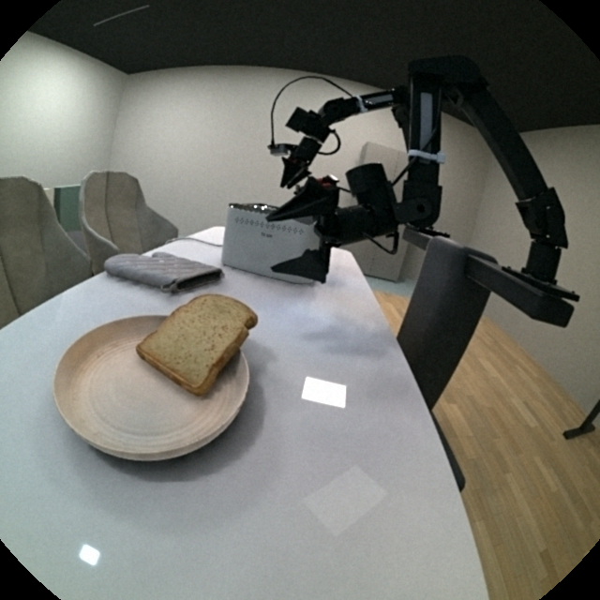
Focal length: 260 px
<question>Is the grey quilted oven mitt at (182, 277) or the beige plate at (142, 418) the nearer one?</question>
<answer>The beige plate.</answer>
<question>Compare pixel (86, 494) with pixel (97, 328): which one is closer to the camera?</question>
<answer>Pixel (86, 494).</answer>
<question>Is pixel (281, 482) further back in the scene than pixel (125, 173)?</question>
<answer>No.</answer>
